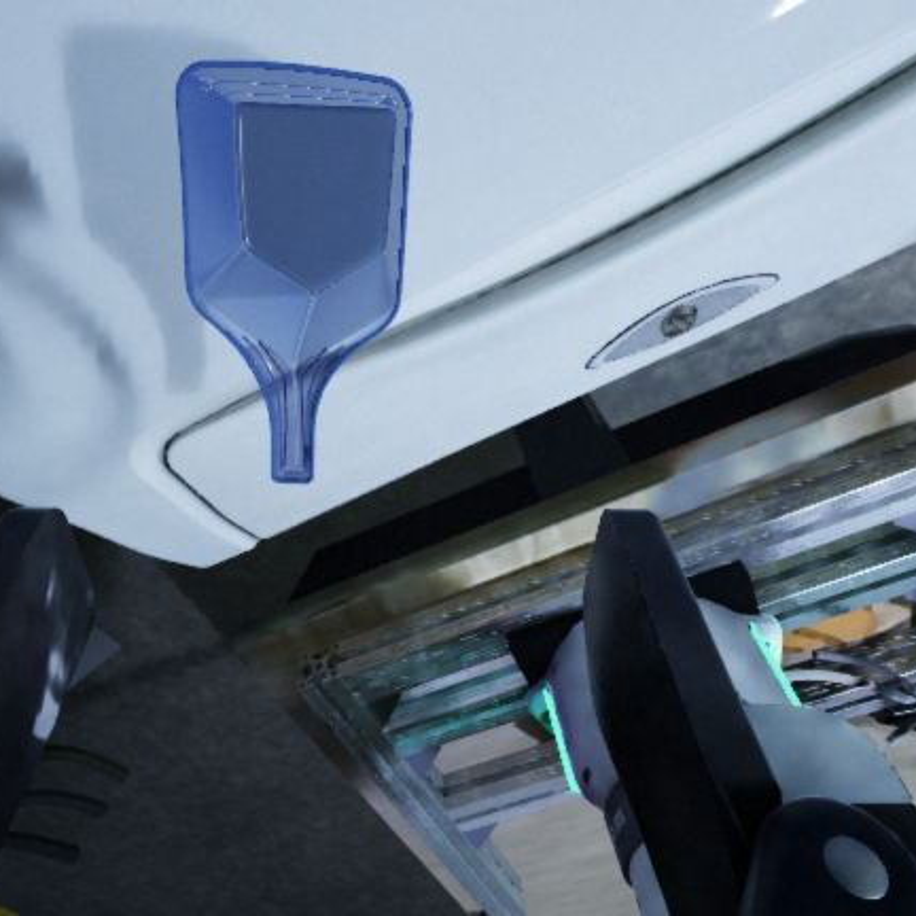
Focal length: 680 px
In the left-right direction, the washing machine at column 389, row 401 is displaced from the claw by 0.6 cm right.
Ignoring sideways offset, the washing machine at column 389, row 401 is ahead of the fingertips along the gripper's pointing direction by 20.2 cm.
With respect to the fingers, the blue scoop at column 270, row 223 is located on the left.
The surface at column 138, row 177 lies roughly 20.0 cm from the fingertips.
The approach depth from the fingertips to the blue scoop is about 17.9 cm.
